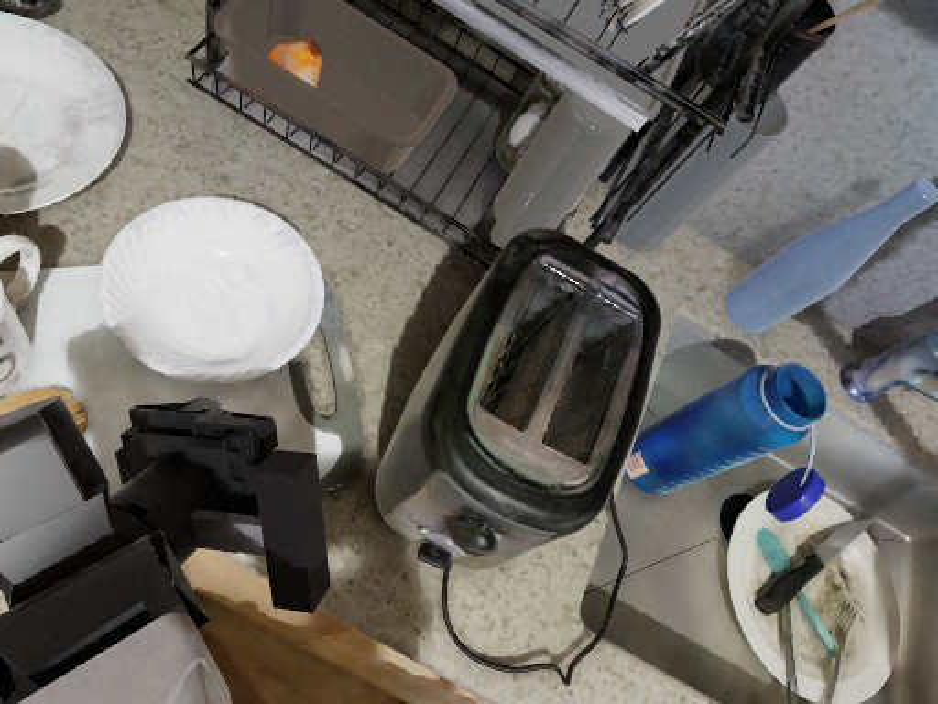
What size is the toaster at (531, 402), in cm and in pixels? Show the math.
Real size ~ 28.0 cm
Opposite edges: (452, 561), (604, 256)
Size in pixels = sqrt((604 - 452)**2 + (561 - 256)**2) = 341 px
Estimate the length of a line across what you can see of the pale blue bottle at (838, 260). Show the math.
Real size ~ 6.1 cm
Opposite edges: (818, 229), (849, 277)
Size in pixels = sqrt((849 - 818)**2 + (277 - 229)**2) = 57 px
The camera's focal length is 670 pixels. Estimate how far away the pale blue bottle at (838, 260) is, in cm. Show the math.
Depth = focal length * real size / size in pixels = 670 * 6.1 / 57 = 71.7 cm
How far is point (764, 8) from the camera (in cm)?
56.2
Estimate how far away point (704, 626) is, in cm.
84.1
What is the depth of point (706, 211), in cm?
85.6
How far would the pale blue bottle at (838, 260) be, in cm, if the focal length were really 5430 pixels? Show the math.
Depth = focal length * real size / size in pixels = 5430 * 6.1 / 57 = 581.1 cm
